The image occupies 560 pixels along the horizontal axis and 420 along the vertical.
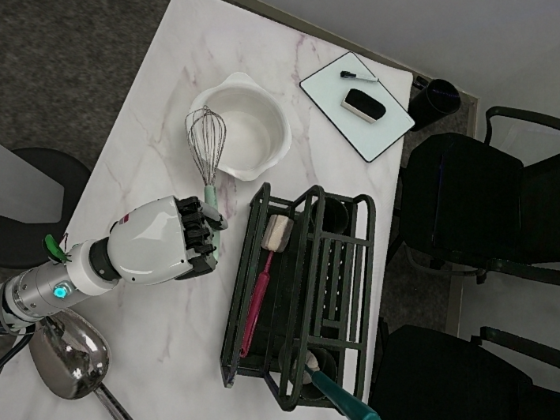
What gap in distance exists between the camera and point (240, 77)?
0.63 m

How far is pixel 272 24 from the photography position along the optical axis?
83.9 cm

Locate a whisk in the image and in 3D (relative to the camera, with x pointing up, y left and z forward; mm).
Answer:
(212, 199), at (17, 104, 448)

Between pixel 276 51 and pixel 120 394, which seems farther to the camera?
pixel 276 51

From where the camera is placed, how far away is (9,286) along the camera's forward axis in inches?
12.64

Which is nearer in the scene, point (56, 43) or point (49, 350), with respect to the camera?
point (49, 350)

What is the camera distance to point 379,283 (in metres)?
0.74

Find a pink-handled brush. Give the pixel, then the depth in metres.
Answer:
(274,231), 0.573 metres

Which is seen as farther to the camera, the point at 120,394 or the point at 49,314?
the point at 120,394

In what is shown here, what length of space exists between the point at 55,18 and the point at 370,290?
189.0 centimetres

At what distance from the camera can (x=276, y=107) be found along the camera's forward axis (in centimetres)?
63.3

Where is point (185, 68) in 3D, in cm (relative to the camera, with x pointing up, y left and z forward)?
(36.2, 24.2, 74.3)

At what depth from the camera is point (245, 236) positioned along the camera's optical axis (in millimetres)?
663

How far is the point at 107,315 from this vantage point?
0.58 metres

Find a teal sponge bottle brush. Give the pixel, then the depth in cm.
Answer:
(358, 412), 29.6 cm

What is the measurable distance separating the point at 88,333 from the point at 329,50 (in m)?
0.92

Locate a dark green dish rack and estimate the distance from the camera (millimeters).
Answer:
(283, 315), 653 millimeters

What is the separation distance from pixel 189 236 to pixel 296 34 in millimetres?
769

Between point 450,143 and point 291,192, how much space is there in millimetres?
867

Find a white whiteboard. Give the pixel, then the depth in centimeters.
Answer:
[394,121], 85.6 centimeters

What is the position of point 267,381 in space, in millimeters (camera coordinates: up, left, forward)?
(-297, 23, 520)

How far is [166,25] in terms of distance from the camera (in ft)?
2.48
